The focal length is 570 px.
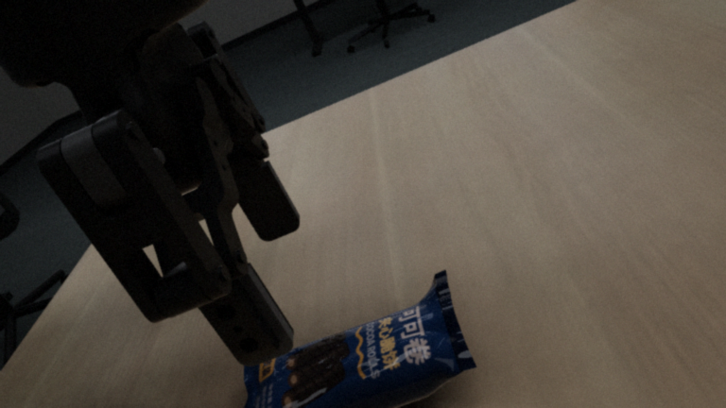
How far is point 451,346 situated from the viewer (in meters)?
0.247

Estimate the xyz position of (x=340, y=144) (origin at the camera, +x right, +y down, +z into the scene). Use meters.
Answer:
(-0.022, -0.060, 0.571)

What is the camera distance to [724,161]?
12.44 inches

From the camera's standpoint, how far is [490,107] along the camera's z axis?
19.67 inches

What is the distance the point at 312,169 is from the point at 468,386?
32.4 centimetres

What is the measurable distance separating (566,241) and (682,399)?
0.372 ft

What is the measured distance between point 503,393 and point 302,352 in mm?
99

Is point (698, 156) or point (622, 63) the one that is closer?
point (698, 156)

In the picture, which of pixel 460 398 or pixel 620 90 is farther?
pixel 620 90

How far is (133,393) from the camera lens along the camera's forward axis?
36.1 centimetres

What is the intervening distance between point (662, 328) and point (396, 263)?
0.161 metres

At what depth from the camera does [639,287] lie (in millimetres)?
267

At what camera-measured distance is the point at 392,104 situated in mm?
605

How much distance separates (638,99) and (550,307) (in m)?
0.209

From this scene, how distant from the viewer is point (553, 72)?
0.506 metres

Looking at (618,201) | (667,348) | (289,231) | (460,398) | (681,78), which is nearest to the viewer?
(667,348)

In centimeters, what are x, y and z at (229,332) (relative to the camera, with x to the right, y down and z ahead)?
(-4.5, 4.4, 19.3)

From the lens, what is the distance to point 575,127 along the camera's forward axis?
1.349 feet

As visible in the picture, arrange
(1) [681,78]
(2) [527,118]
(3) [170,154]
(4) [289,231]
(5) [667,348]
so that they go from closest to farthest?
(3) [170,154], (5) [667,348], (4) [289,231], (1) [681,78], (2) [527,118]

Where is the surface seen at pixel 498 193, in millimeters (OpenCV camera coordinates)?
(91, -7, 381)

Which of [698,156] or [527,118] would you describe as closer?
[698,156]

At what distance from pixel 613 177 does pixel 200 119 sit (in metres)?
0.259

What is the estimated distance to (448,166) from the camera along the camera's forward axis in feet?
1.445
